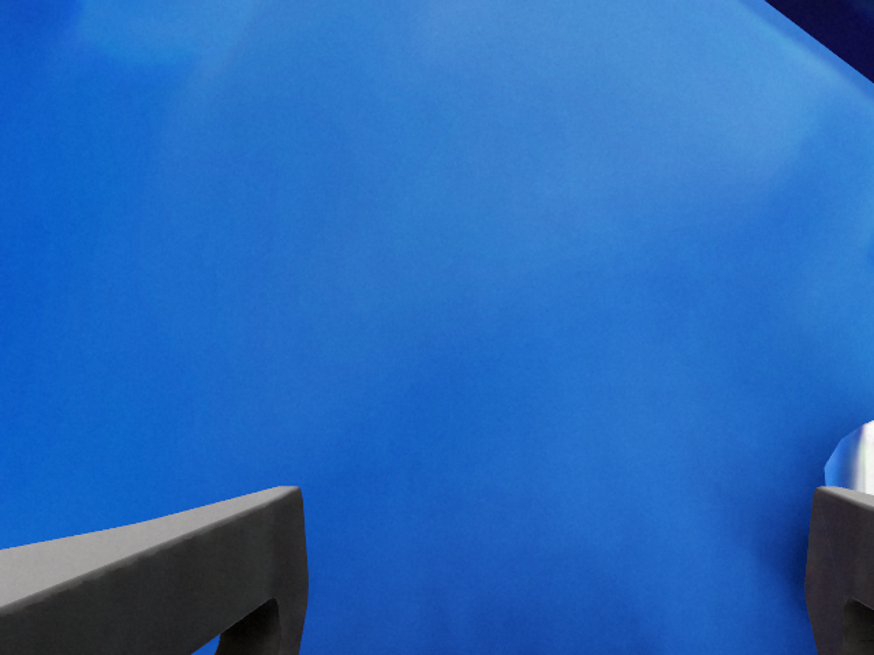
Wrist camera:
Distance from the jaw tips to the point at 144,124 along the approach axis? I need it in centimetres. Reply in plain English.
In the gripper's forward direction, the gap from the tips to the point at 144,124 measures 13.8 cm.

How far off is the point at 135,519 from the hand's fingertips? I need it in centimetres. Reply in plain English.
The point at 135,519 is located 12.0 cm from the end effector's fingertips.

What lateral correction lines the TCP up with the point at 144,124? I need it in centimetres. Reply in plain English.
Relative to the jaws, the side-to-side position of the point at 144,124 is 8.8 cm to the left.

What is the projected distance from the fingertips to the point at 720,329 along the approach direction? I need it in centimetres. Reply in plain English.
Along the tool axis, the point at 720,329 sits beyond the tool tip by 10.2 cm.

Check the wrist cam and decide if the hand goes up or down to aim at the point at 144,124. Reply in plain English.
To face the point at 144,124 head-on, the arm should shift in its camera frame up.

The point at 720,329, relative to the gripper: left side or right side? Reply in plain English.
The point at 720,329 lies to the gripper's right.

